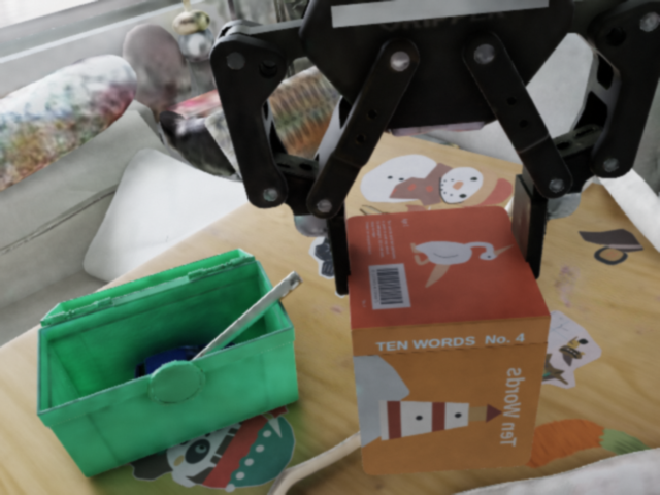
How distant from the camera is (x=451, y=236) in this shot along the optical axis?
26.6 cm

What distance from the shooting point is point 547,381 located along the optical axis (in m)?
0.39

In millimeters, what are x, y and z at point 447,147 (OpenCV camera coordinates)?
(117, -100, 657)

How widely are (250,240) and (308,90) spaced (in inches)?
41.21

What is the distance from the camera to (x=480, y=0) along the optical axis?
193 millimetres

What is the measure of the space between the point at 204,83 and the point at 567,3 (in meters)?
2.03

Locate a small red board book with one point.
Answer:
(465, 322)

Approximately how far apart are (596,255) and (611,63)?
30.6cm

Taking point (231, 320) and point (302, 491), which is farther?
point (231, 320)

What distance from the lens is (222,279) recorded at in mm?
421

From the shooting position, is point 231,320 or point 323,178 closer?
point 323,178

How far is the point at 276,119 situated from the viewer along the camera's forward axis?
56.75 inches

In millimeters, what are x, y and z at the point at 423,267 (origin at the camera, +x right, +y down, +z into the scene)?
(36, 8, 251)

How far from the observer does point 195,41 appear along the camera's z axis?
2016 millimetres

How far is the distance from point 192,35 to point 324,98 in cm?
67.1

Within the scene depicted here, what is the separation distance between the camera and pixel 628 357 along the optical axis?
0.40 meters

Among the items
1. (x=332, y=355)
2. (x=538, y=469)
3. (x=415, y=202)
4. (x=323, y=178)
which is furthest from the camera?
(x=415, y=202)

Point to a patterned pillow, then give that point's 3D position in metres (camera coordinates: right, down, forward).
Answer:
[52,101], at (-0.680, -0.357, 1.605)

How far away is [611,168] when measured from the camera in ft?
0.73
